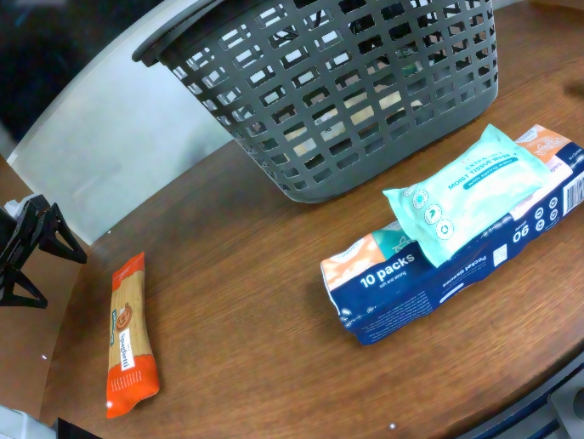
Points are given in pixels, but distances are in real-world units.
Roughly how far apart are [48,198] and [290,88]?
84.7cm

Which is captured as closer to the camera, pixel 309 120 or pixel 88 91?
pixel 309 120

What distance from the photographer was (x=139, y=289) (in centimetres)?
44.9

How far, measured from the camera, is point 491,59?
29.8 centimetres

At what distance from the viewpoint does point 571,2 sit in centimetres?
45.8

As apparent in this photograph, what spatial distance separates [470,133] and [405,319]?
276 mm

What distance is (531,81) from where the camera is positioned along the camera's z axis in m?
0.363

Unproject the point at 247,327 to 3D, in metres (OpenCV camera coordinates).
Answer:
(-0.049, 0.118, 0.327)

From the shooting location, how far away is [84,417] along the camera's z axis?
1.126 ft

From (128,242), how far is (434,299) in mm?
672

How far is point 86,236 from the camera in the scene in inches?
32.50

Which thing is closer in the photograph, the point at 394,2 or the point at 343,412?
the point at 343,412

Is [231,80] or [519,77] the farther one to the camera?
[519,77]

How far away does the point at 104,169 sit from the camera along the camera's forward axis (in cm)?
72.5

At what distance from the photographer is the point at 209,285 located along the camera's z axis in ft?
1.345

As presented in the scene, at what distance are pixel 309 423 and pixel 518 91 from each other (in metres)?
0.519

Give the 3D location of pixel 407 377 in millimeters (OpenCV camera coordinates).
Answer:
(90, 123, 210)
